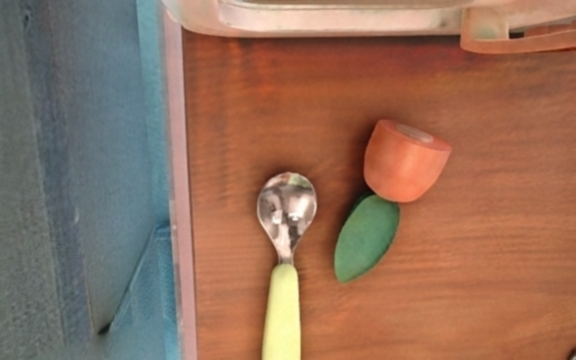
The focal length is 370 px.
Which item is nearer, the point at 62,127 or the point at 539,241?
the point at 539,241

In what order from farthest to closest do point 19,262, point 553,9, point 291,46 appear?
point 19,262 > point 291,46 > point 553,9

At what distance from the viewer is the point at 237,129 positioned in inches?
7.72

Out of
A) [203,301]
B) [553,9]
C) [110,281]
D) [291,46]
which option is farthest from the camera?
[110,281]

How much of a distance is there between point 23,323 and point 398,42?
0.29 m

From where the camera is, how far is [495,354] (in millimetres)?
254

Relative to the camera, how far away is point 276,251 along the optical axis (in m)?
0.21

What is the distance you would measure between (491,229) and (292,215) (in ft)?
0.41

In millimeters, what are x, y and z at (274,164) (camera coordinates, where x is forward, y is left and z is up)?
(203, 8, 9)

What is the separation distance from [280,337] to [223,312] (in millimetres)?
36

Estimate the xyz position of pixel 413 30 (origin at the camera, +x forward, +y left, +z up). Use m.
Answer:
(0.176, -0.059, 0.071)

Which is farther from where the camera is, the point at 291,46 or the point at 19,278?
the point at 19,278

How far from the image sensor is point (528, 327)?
25.3 cm

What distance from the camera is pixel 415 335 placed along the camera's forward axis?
0.793 ft

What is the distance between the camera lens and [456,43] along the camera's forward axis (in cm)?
20.2

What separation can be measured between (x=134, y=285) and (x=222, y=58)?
0.31 m

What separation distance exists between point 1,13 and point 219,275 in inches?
7.92

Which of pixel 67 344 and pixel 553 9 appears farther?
pixel 67 344

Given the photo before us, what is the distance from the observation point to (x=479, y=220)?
229 millimetres

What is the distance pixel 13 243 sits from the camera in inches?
9.12

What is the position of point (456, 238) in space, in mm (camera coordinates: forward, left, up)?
(229, -104, -36)

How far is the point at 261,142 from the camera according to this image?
200 millimetres

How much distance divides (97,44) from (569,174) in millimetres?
372
